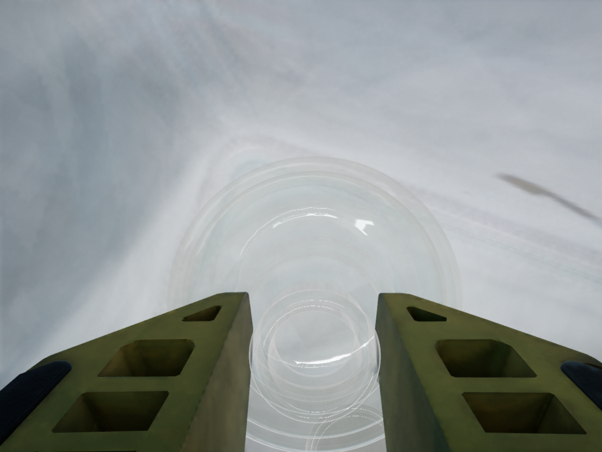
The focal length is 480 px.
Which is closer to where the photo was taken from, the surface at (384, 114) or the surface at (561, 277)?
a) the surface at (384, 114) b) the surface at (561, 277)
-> a)
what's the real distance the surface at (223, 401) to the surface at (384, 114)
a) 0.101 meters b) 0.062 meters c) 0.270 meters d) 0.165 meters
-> a)
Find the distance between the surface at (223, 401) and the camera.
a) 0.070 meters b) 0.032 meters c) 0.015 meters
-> a)
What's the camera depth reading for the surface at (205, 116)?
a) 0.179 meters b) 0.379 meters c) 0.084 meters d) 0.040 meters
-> a)
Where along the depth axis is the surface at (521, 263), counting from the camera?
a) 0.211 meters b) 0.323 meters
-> a)
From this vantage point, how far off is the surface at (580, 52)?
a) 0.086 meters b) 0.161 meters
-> a)
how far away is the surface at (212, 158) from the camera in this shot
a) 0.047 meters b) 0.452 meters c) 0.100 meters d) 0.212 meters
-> d)
